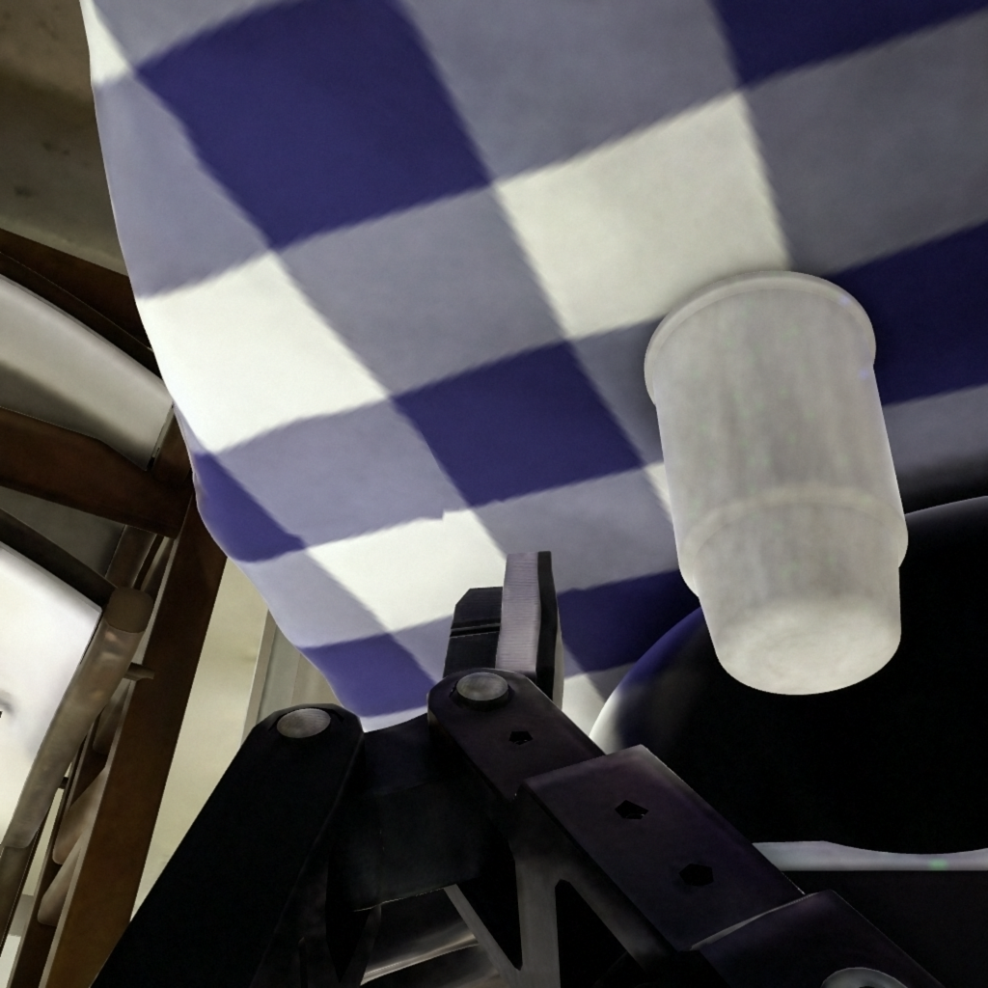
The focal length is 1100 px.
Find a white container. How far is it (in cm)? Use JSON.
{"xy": [748, 454], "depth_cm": 18.2}
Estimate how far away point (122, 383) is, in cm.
65.5
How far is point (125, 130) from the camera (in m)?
0.188
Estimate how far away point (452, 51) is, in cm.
17.5
